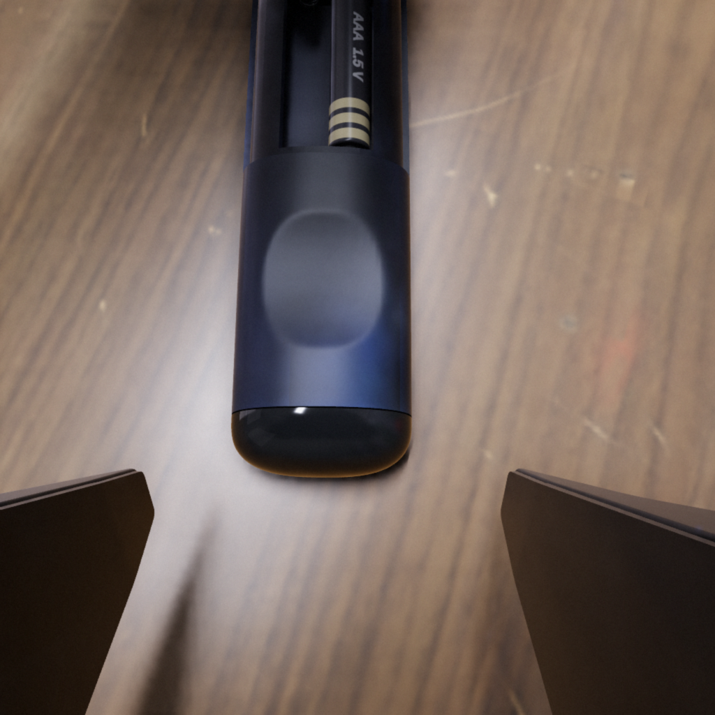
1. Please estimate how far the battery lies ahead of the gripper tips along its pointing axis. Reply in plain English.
For the fingertips to be even with the battery, the arm must advance 8.4 cm.
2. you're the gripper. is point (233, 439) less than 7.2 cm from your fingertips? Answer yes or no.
Yes
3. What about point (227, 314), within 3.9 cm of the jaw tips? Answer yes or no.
No
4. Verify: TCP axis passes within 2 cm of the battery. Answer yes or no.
No
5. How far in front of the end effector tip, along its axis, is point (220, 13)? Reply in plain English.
The fingertips would draw even with point (220, 13) after a forward move of 12.9 cm.
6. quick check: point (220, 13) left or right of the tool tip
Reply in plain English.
In the photo, point (220, 13) is found to the left of the gripper.
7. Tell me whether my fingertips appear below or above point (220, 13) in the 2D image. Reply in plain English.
In the 2D image, the fingertips are below point (220, 13).
